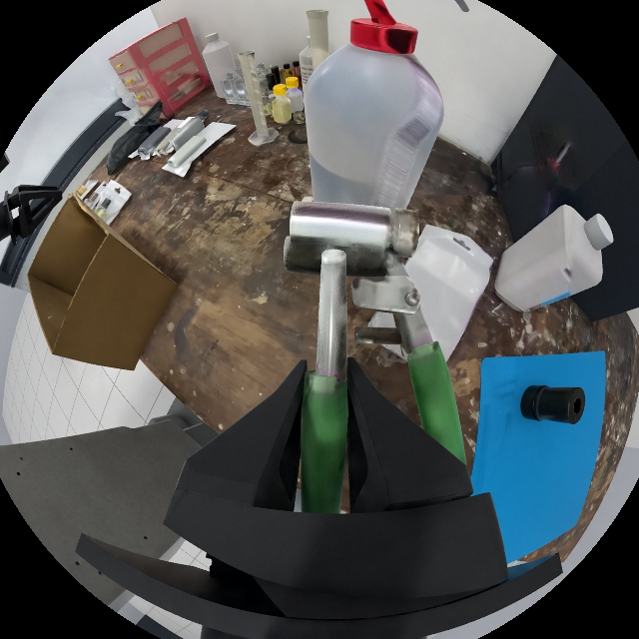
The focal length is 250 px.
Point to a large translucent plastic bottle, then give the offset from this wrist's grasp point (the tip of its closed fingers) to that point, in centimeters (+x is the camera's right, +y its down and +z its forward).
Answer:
[369, 139], offset (2.0, -10.8, -2.3)

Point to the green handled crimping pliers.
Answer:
[338,246]

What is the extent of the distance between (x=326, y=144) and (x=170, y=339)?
0.857 ft

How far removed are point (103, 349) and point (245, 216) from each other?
232mm

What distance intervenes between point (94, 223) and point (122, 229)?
6.7 centimetres

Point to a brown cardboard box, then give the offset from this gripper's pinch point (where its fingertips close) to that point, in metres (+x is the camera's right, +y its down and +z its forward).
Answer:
[76, 301], offset (-0.218, -0.040, 0.026)

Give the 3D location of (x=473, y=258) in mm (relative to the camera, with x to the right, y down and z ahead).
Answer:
(173, -69, 232)

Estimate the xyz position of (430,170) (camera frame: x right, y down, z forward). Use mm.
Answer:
(164, -220, 291)

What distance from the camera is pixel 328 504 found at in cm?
8.4

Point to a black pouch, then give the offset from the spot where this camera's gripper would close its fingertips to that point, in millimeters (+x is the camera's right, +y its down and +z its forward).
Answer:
(150, 127), offset (-362, -431, 203)

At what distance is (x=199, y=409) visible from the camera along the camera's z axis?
237 millimetres

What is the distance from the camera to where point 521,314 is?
9.60 inches

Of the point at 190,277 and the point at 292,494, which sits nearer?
the point at 292,494

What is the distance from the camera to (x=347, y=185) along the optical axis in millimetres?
129

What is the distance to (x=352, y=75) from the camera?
6.8 cm

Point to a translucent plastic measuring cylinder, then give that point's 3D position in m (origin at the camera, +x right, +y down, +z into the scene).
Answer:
(254, 94), at (-0.089, -0.305, 0.225)

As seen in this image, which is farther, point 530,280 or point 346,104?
point 530,280

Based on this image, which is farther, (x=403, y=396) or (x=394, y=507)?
(x=403, y=396)

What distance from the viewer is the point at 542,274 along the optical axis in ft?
0.560

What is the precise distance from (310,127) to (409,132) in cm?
5.5

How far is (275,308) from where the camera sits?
257 millimetres

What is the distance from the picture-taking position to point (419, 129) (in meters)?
0.084
